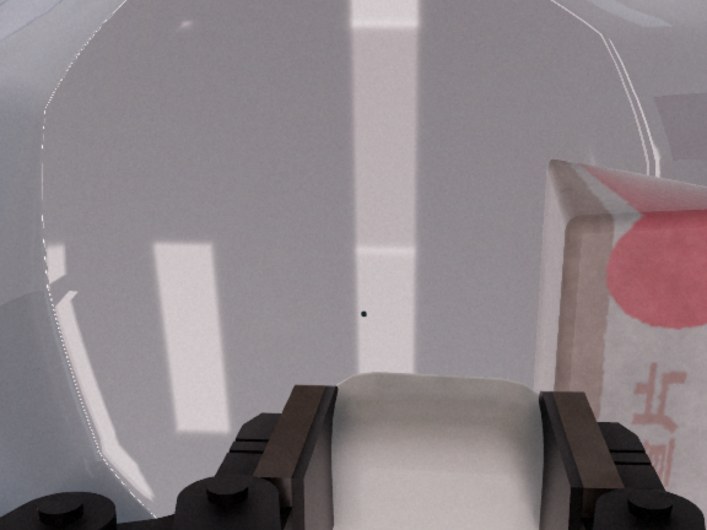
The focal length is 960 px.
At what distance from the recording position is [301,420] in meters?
0.139

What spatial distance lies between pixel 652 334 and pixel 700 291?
0.019m

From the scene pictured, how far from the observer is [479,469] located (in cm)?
14.5

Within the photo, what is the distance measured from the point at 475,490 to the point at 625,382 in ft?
0.523

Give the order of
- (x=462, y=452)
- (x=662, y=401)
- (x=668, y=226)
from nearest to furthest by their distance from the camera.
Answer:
(x=462, y=452)
(x=668, y=226)
(x=662, y=401)

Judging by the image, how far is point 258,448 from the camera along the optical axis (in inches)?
5.47

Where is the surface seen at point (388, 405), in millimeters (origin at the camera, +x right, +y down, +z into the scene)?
(5, 22, 148)

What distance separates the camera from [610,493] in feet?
0.371

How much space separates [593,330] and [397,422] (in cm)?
15.2

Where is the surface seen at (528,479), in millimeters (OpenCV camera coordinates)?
(27, 33, 145)

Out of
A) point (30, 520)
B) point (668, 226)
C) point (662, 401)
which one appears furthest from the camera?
point (662, 401)

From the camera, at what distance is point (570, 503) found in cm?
11.8

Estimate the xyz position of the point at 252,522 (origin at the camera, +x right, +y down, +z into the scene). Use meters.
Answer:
(-0.011, 0.029, 0.107)

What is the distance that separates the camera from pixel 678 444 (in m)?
0.302

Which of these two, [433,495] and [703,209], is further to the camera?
[703,209]

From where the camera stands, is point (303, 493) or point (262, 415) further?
point (262, 415)

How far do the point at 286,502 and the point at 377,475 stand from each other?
28 mm

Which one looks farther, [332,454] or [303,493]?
[332,454]

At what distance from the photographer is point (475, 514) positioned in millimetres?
148

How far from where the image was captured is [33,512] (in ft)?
0.362

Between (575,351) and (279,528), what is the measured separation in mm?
196

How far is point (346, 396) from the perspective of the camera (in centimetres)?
15.2

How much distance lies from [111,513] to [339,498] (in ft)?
0.159
